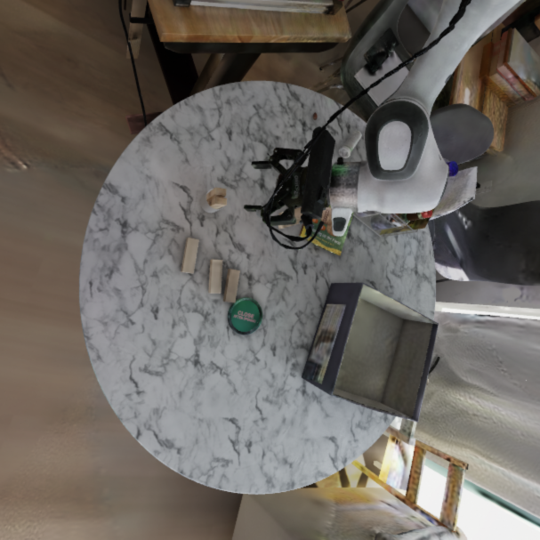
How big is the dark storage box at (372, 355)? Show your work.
Physical span ≈ 27.9 cm
Opposite edges: (357, 404), (391, 298)
Apparent span = √((391 - 357)² + (404 - 298)²) = 111 px
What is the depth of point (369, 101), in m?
1.404
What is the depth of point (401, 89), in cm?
53.8
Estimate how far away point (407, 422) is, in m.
1.310
